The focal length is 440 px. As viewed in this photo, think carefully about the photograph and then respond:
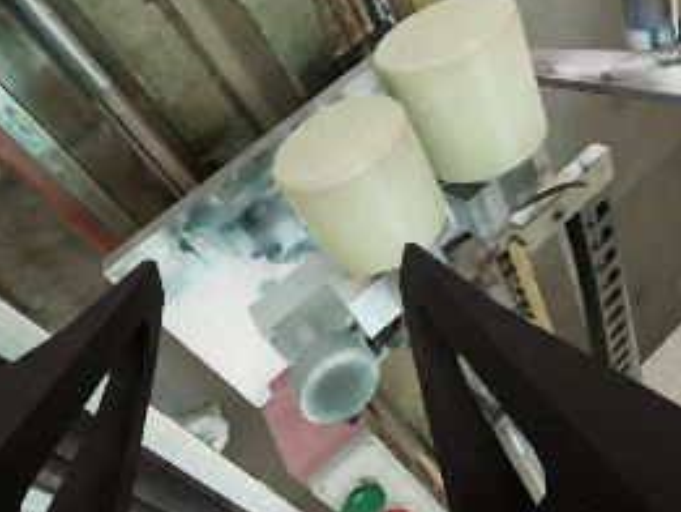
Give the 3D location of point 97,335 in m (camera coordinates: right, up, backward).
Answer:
(-0.043, -0.013, -0.078)

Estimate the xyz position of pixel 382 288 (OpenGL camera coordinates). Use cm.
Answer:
(2.0, -1.3, -25.1)

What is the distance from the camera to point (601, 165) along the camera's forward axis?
1.702 feet

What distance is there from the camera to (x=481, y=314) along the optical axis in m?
0.081

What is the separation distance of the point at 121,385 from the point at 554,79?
1.048 feet

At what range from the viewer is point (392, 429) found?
2.161 feet

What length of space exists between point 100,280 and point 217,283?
34.98 inches

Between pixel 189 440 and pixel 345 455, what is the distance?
126 millimetres

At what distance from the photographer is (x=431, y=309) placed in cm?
9.9

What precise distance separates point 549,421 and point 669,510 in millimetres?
15

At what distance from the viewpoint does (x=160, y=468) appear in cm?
41.9

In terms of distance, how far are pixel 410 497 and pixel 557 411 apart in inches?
17.85

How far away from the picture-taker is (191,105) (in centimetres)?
36.9

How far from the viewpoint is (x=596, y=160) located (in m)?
0.510

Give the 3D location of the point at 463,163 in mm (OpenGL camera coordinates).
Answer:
(58, 48, -217)

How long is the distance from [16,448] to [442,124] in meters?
0.189

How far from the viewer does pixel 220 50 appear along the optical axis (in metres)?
0.358

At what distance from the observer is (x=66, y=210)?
1.221ft
